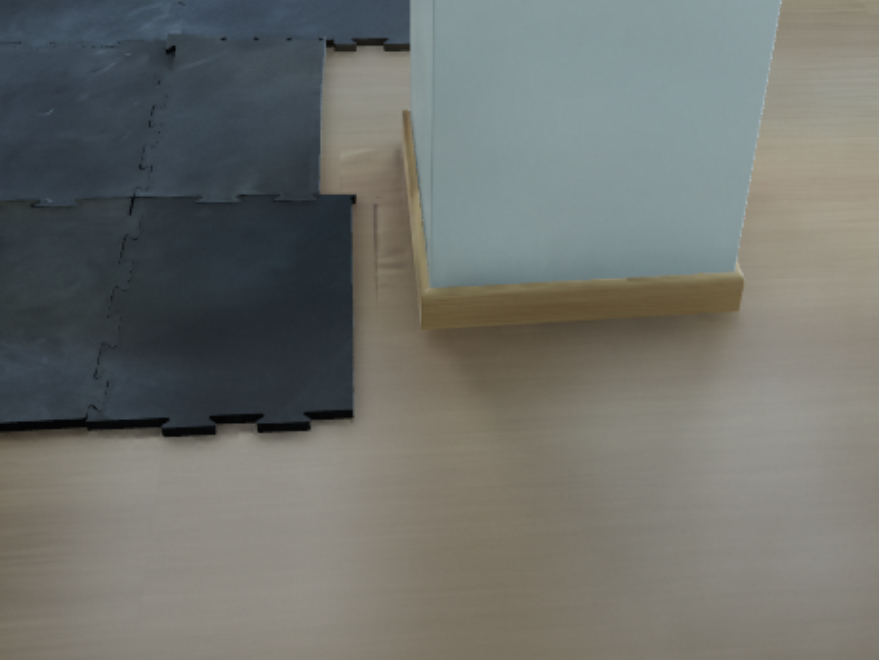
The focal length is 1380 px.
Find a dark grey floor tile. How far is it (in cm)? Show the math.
Pixel: (195, 306)
Edges: (108, 313), (352, 315)
Apparent size = sqrt((352 - 108)^2 + (315 - 313)^2) = 244 px
Actual size: about 33.9 cm
Depth = focal length * actual size / apparent size = 1380 * 33.9 / 244 = 191.7 cm
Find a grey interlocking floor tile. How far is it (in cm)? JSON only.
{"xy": [90, 123], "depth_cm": 232.2}
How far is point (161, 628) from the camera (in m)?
1.553
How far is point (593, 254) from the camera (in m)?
1.982
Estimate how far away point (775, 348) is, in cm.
201.6
